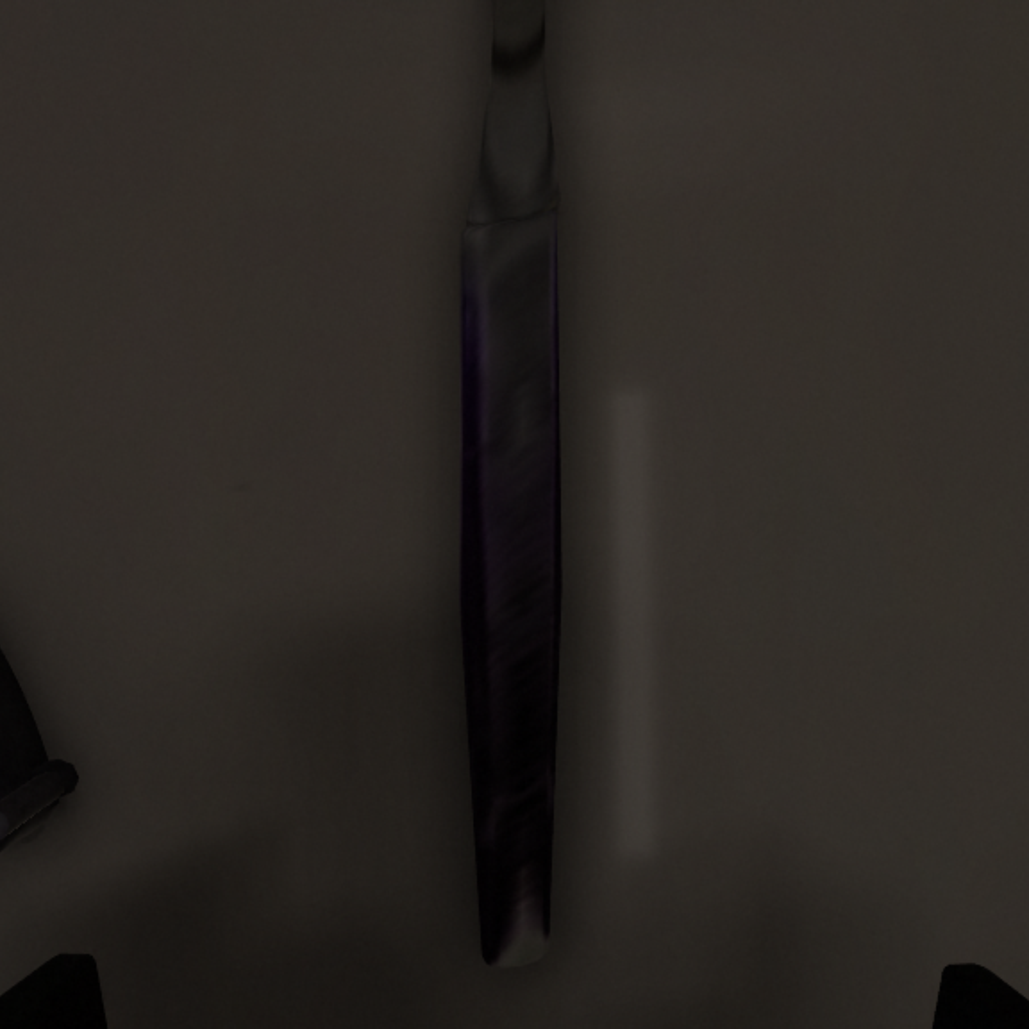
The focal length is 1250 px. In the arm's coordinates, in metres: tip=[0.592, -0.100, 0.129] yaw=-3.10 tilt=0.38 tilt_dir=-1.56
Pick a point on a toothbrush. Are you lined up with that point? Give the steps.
Toothbrush: pixel (513, 763)
Going straight down, the gripper lands at: (514, 772)
Offset right in the image ≈ 0.000 m
Offset up in the image ≈ 0.002 m
Image right, in the arm's axes = (cos(yaw), sin(yaw)) = (cos(-3.10), sin(-3.10)) = (-0.999, -0.042)
Image up, in the arm's axes = (-sin(yaw), cos(yaw)) = (0.042, -0.999)
Move = offset right * image right + offset up * image up = 0.000 * (-0.999, -0.042) + 0.002 * (0.042, -0.999) = (0.000, -0.002) m
Goal = tip + move = (0.592, -0.100) + (0.000, -0.002) = (0.592, -0.102) m
Distance to move = sqrt(0.000^2 + (-0.002)^2) = 0.002 m
Lined up (within 0.02 m)? 0.002 < 0.02, so yes
